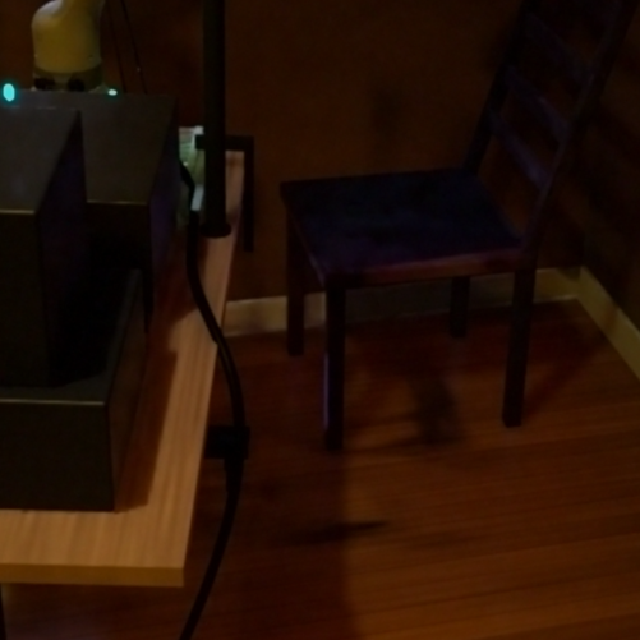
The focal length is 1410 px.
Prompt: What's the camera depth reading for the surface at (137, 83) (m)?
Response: 3.18m

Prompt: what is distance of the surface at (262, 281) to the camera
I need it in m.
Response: 3.50m

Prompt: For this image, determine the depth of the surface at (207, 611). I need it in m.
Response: 2.66m

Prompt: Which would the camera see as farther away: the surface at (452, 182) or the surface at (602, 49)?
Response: the surface at (452, 182)

